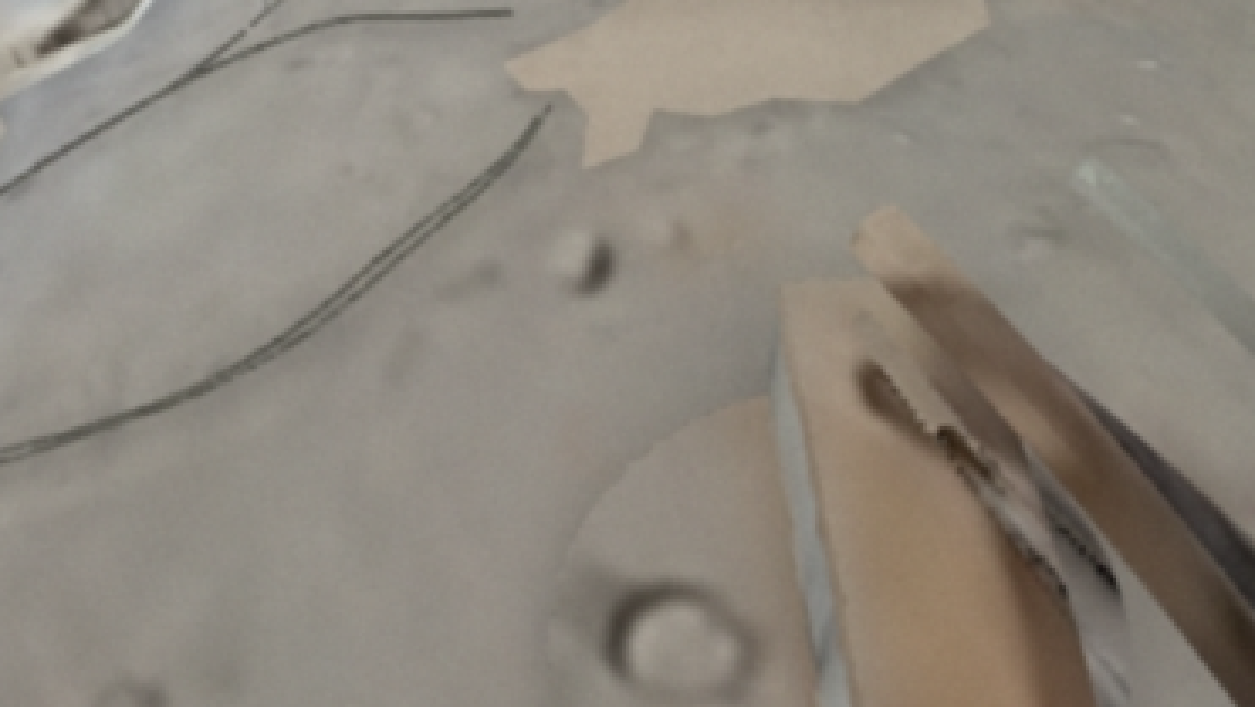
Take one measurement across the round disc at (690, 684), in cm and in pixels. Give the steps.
Real span ≈ 3.4 cm
Endpoints: (555, 706), (818, 665)
Apparent span = sqrt((818 - 555)^2 + (706 - 665)^2) = 266 px
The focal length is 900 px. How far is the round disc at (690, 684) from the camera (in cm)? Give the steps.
Distance from the camera = focal length * real span / apparent span = 900 * 3.4 / 266 = 11.5 cm
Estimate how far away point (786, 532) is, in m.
0.121
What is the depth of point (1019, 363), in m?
0.079
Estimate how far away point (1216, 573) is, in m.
0.071
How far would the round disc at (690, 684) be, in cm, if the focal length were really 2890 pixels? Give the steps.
Distance from the camera = focal length * real span / apparent span = 2890 * 3.4 / 266 = 36.9 cm
